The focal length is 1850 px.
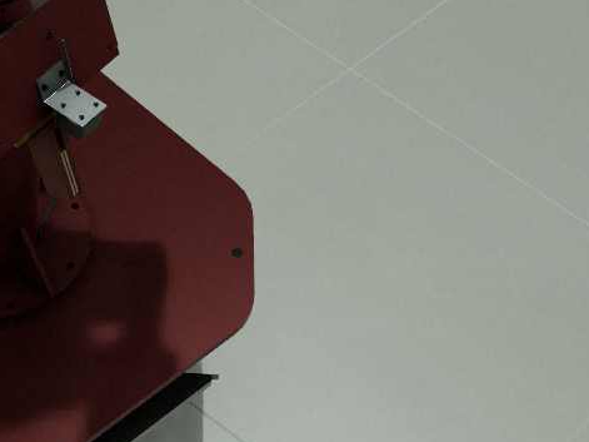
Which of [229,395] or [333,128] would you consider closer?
[229,395]

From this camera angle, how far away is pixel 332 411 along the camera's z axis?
7.375ft

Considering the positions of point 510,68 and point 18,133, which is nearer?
point 18,133

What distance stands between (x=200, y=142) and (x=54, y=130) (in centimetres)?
120.5

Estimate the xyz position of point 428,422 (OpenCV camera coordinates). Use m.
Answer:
(0.164, 0.246, 2.257)

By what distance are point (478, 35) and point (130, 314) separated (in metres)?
0.919

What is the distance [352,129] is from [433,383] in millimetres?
433

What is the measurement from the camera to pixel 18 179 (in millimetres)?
1919

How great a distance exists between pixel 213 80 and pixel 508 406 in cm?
64.3

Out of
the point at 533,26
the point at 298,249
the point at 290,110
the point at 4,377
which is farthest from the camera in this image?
the point at 533,26

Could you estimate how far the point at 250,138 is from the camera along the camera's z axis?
252.5cm

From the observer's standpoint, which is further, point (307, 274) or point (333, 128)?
point (333, 128)

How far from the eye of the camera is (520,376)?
2.323 m

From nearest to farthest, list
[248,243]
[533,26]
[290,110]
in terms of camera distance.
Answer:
[248,243] → [290,110] → [533,26]

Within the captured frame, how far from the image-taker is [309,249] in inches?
94.88

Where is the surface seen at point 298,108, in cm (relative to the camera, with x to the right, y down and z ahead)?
(0.5, -15.7, 257.5)

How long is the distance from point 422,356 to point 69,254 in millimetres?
512

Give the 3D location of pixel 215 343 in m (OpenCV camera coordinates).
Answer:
(-0.086, 0.133, 2.006)

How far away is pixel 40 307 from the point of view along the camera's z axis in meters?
2.000

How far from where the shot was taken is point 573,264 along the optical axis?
2457 millimetres

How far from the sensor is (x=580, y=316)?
2.401m

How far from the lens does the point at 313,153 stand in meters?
2.523

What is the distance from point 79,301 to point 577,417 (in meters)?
0.666
